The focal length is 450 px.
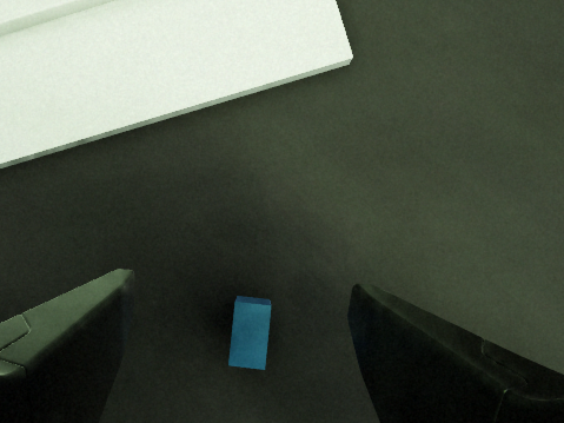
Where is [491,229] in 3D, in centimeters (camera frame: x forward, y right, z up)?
(18.0, 7.8, -0.7)

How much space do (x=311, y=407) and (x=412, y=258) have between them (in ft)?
0.224

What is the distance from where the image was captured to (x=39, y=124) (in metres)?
0.165

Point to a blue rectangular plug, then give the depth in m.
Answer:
(250,321), 0.145 m

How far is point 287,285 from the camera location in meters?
0.174

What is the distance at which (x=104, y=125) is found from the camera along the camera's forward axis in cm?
16.7

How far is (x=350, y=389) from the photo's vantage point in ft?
0.565

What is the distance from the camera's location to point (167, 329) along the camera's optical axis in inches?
6.67

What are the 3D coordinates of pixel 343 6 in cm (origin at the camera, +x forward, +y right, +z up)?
(18.2, 2.3, 8.1)

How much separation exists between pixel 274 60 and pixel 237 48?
15 mm

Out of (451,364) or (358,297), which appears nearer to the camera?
(451,364)

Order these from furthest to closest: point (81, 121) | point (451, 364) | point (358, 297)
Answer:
point (81, 121) → point (358, 297) → point (451, 364)

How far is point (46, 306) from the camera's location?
2.90 inches

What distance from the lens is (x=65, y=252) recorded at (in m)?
0.169

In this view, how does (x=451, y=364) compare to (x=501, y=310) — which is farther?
(x=501, y=310)

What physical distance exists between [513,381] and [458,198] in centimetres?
12.2

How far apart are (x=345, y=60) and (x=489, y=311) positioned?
109 mm

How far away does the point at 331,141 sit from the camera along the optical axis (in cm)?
17.8
